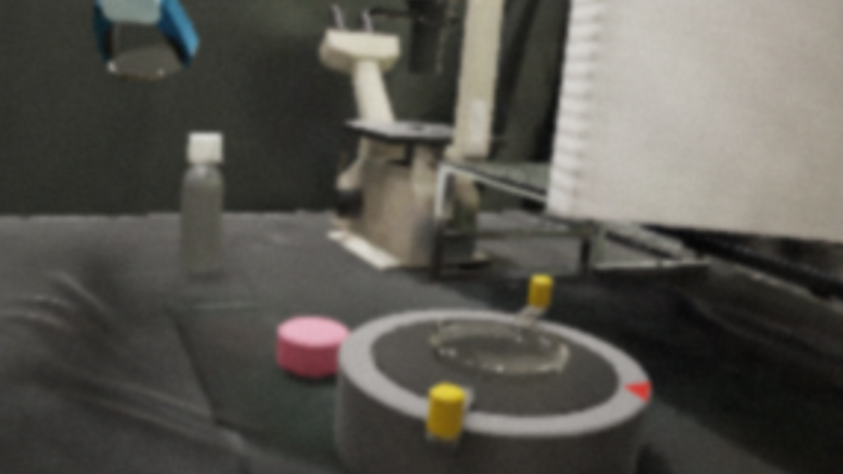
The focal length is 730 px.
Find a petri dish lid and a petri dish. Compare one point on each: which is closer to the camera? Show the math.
Petri dish lid: pixel (128, 66), depth: about 74.5 cm
Petri dish: pixel (486, 348), depth: about 51.8 cm
Depths: 51.8 < 74.5
Answer: petri dish
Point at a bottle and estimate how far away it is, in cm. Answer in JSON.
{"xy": [199, 250], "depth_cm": 79.3}
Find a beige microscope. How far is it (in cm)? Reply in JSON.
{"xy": [368, 202], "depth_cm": 102.4}
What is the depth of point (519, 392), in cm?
45.2
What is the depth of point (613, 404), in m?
0.45
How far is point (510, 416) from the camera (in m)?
0.42
